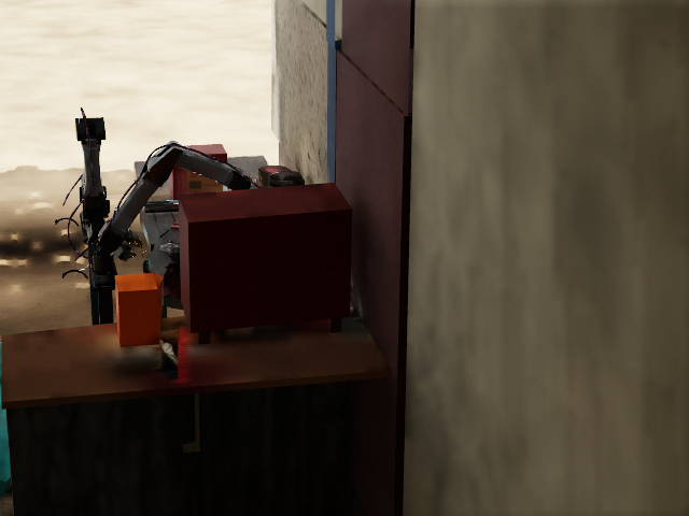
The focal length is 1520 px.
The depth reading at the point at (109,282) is 456 centimetres.
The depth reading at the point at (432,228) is 339 centimetres.
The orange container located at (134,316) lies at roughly 388 centimetres from the camera.
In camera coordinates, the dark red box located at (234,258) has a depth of 385 centimetres.
